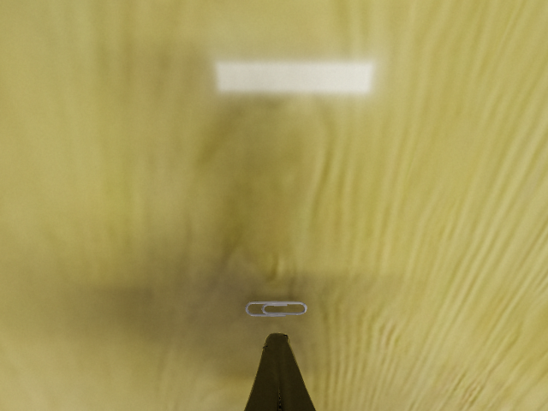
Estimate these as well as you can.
The white paper clip located at column 265, row 313 lies at roughly 107mm from the camera.
Comparing pixel column 165, row 25 and pixel column 196, row 312, the smaller distance from the camera belongs to pixel column 165, row 25.
The depth of pixel column 331, row 353 is 121mm.
The camera is separated from pixel column 516, row 349 by 122mm.
Of pixel column 217, row 186 and pixel column 224, row 312, the lower depth value goes to pixel column 217, row 186.
Looking through the camera, pixel column 350, row 247 is about 96mm away.
